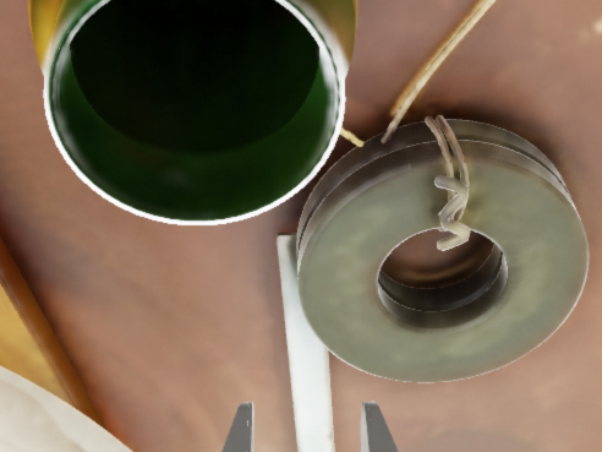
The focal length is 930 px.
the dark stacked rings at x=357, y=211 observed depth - 0.206 m
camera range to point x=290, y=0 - 0.107 m
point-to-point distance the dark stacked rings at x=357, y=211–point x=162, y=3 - 0.061 m
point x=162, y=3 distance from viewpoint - 0.186 m
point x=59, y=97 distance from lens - 0.113 m
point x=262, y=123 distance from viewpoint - 0.151 m
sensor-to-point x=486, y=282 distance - 0.233 m
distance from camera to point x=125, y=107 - 0.152 m
